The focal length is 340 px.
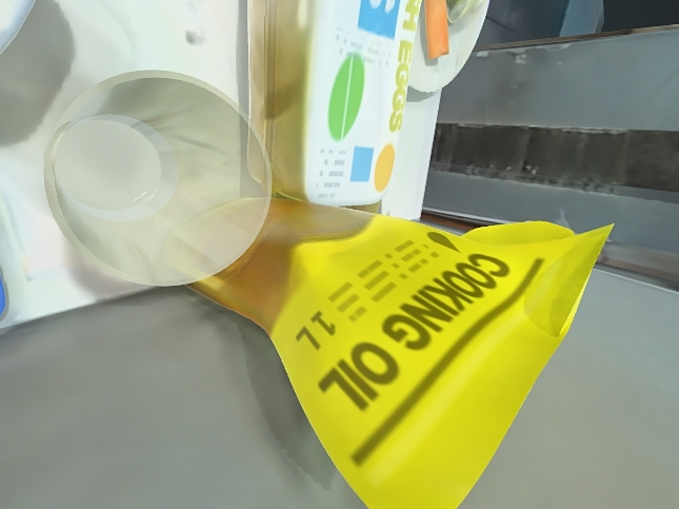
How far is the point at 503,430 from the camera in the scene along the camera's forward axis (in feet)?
0.322

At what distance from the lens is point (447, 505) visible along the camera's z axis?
0.089m

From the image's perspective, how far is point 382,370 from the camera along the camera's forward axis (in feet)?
0.382

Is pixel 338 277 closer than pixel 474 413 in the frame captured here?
No

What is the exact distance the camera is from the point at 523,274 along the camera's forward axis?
15.8cm

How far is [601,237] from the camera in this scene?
0.485 feet

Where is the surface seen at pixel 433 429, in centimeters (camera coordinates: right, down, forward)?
(2.8, 5.3, 10.0)

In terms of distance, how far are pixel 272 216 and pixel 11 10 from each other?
0.136m

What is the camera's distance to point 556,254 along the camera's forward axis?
156 mm

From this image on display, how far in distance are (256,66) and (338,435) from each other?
0.813ft

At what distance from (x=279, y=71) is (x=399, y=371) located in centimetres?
20.5

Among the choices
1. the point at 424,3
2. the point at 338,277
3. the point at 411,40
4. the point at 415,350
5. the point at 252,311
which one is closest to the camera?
the point at 415,350

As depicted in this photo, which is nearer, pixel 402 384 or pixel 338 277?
pixel 402 384

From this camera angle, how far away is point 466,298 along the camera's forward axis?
14.8 centimetres

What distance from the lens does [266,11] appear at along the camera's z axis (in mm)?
215

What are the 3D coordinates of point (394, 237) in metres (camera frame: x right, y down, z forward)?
(0.027, -0.008, 0.172)

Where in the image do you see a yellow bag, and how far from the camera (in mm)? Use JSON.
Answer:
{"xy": [415, 348], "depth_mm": 123}

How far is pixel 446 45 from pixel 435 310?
0.389m
